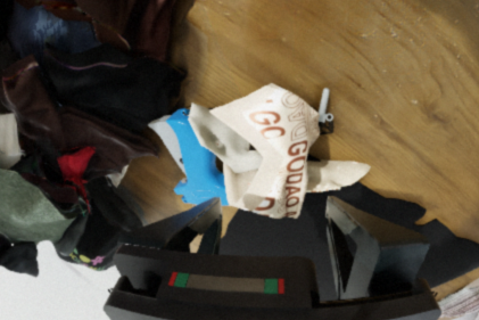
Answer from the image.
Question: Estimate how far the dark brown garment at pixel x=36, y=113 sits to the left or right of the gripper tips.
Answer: 216 millimeters to the left

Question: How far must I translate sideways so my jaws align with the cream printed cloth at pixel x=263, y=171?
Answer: 9 millimeters to the left

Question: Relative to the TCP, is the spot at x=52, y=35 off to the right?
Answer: No

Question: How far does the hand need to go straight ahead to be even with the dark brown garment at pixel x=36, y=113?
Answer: 27 millimeters

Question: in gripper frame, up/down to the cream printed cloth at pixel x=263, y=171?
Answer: 10 millimeters up

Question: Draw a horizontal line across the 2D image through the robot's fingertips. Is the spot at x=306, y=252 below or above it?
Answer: Below

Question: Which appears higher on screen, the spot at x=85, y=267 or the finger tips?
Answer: The finger tips

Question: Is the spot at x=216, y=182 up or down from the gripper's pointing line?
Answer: Down

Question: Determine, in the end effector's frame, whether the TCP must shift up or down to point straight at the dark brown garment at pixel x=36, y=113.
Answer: Up

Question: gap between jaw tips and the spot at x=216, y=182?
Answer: 132 millimeters

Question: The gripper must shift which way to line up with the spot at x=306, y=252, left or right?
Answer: Right

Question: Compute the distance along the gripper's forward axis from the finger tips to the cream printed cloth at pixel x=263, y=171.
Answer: 32 millimeters

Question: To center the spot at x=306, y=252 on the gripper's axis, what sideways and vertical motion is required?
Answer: 41 millimeters to the right; 167 millimeters down

